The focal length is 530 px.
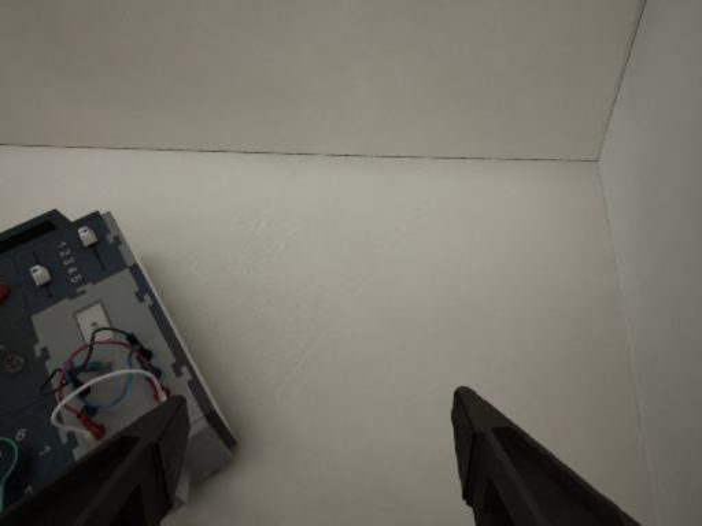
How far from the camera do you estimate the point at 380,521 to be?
445 millimetres

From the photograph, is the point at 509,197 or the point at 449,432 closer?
the point at 449,432

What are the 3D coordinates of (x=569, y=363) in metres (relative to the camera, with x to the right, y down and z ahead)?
(0.218, 0.100, 0.523)

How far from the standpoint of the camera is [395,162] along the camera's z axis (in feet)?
2.46

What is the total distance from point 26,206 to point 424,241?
1.888 feet

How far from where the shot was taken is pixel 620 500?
1.438 ft

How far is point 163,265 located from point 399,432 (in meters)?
0.36

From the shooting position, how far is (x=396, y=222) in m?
0.67

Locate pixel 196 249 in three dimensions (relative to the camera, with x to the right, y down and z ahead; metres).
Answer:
(-0.198, -0.017, 0.673)

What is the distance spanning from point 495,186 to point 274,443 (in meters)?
0.43

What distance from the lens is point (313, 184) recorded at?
2.413 feet

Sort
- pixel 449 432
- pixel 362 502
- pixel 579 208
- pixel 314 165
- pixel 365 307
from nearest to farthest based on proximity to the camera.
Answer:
pixel 362 502 → pixel 449 432 → pixel 365 307 → pixel 579 208 → pixel 314 165

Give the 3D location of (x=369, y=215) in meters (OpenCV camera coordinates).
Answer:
(0.024, -0.062, 0.685)

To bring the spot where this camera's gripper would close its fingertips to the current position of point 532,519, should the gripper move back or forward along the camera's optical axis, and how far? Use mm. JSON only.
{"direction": "back", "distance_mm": 46}

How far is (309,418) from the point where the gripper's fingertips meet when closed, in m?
0.39

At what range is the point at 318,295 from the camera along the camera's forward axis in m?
0.61

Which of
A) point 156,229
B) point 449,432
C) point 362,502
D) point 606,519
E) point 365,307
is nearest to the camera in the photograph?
point 606,519

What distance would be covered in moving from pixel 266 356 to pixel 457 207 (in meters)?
0.31

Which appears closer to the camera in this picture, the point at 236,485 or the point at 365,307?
the point at 236,485

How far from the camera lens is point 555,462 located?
0.346ft

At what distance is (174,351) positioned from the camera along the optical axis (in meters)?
0.47

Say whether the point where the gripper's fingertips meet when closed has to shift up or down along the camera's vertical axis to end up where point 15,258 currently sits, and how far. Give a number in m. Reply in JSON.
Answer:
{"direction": "up", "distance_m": 0.050}

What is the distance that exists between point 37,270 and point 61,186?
11.93 inches

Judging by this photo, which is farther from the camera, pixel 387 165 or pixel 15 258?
pixel 387 165

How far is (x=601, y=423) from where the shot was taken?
1.579ft

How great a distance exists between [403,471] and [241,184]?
45.7 centimetres

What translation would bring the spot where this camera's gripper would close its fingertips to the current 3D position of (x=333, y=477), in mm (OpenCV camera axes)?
(-7, 148, 336)
